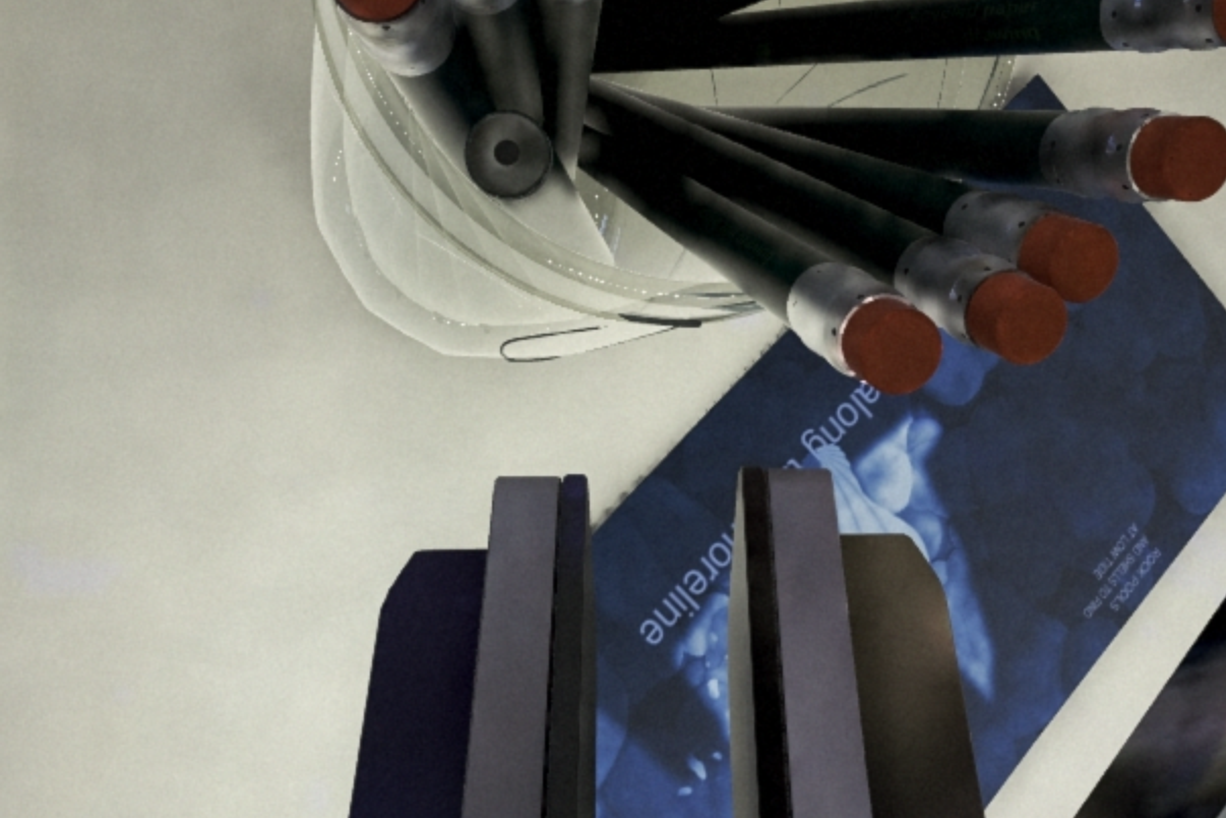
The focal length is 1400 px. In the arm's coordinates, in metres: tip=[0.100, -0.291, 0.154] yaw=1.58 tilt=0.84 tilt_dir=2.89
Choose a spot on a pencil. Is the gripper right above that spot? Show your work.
Pencil: at (511, 145)
Where the gripper would land: (401, 512)
Offset right in the picture ≈ -0.010 m (as if seen from straight overhead; perspective puts the point's pixel right of the landing spot)
Offset up in the picture ≈ 0.033 m
Picture right, in the arm's axes = (cos(yaw), sin(yaw)) = (cos(1.58), sin(1.58)) = (-0.009, 1.000)
Picture up, in the arm's axes = (-sin(yaw), cos(yaw)) = (-1.000, -0.009)
Move = offset right × picture right + offset up × picture up = -0.010 × (-0.009, 1.000) + 0.033 × (-1.000, -0.009) = (-0.033, -0.010) m
Goal = tip + move = (0.100, -0.291) + (-0.033, -0.010) = (0.067, -0.301) m
Length of the move = √((-0.033)² + (-0.010)²) = 0.034 m
Lined up (within 0.02 m)? 0.034 ≥ 0.02, so no
